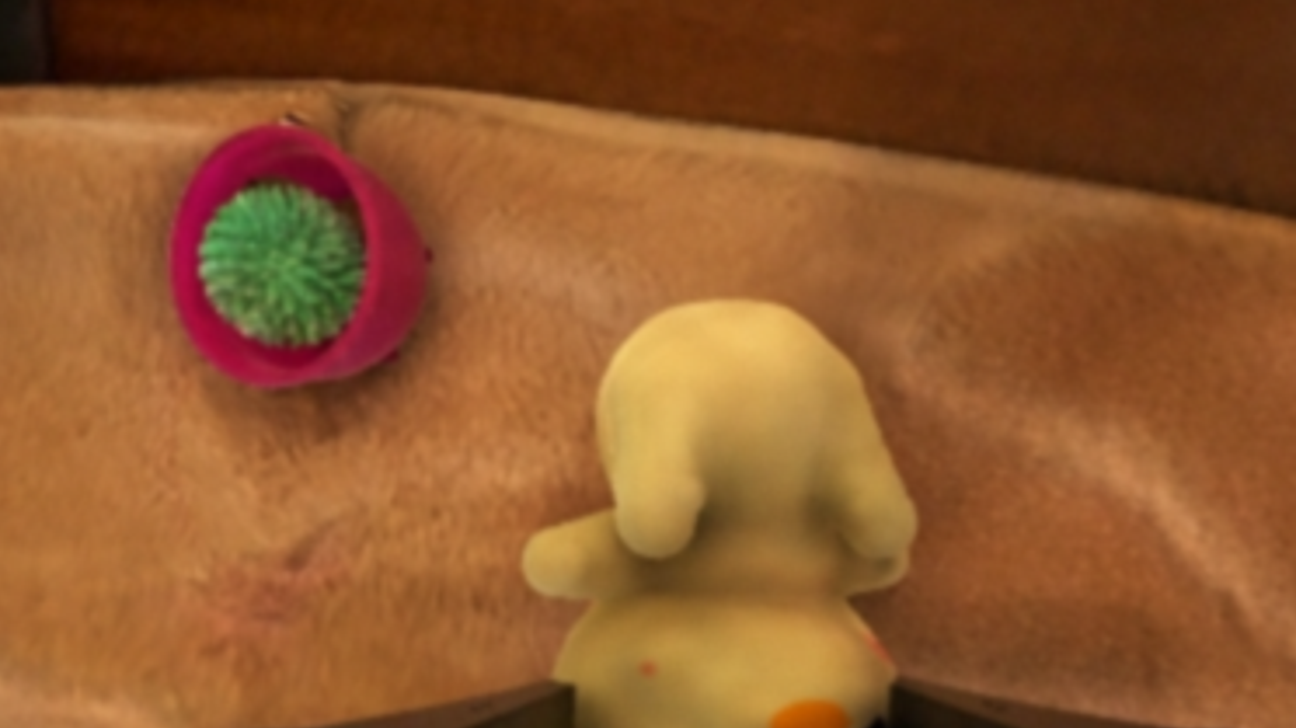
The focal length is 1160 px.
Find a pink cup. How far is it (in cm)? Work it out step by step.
Position in the image: (214, 182)
Endpoints: (167, 256), (431, 256)
Size in pixels = 431 - 167 = 264 px
Real size ≈ 6.2 cm
Depth = focal length × real size / size in pixels = 1160 × 6.2 / 264 = 27.2 cm
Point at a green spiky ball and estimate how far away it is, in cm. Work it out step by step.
Position in the image: (308, 297)
Endpoints: (282, 188), (282, 347)
Size in pixels = 347 - 188 = 159 px
Real size ≈ 3.7 cm
Depth = focal length × real size / size in pixels = 1160 × 3.7 / 159 = 27.0 cm
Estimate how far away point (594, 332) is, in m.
0.28
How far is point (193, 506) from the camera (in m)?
0.32
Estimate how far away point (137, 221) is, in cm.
29.6
